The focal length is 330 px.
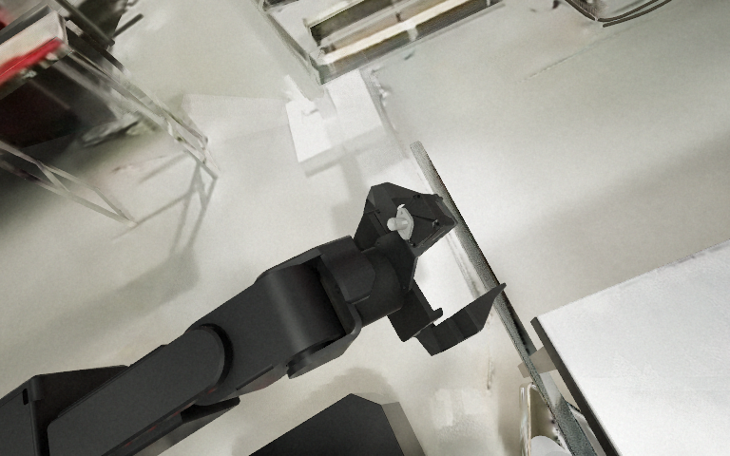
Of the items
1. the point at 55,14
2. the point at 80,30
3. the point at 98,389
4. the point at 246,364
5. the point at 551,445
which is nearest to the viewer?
the point at 246,364

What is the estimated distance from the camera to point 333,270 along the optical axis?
24.2cm

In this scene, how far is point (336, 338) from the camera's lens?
24.2 centimetres

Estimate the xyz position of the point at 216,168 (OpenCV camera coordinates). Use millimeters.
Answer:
(-783, -313, 1764)

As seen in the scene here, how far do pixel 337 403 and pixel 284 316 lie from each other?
0.79m

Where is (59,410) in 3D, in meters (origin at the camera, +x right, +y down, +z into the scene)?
(-0.232, 0.139, 0.254)

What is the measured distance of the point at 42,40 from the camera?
1182 millimetres

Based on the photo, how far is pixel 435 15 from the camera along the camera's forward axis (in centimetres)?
171.9

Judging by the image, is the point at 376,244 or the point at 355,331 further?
the point at 376,244

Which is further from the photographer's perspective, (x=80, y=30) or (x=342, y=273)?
(x=80, y=30)

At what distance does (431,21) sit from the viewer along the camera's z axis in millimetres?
1713

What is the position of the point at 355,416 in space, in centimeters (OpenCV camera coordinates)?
(-2.6, 48.9, 86.8)

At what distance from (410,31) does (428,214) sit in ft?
6.06

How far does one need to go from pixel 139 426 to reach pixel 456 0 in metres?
2.07

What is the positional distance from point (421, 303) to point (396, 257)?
1.48 inches

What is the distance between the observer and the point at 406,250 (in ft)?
0.77

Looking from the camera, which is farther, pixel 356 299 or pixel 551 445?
pixel 551 445

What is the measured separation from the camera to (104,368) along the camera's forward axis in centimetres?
30.2

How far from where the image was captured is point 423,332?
290 mm

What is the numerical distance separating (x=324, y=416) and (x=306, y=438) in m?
0.07

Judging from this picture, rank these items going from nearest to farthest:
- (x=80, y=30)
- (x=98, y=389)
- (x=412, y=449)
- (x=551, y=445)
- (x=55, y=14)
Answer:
(x=98, y=389) < (x=551, y=445) < (x=412, y=449) < (x=55, y=14) < (x=80, y=30)

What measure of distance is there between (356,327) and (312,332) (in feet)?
0.10

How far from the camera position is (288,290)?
230mm
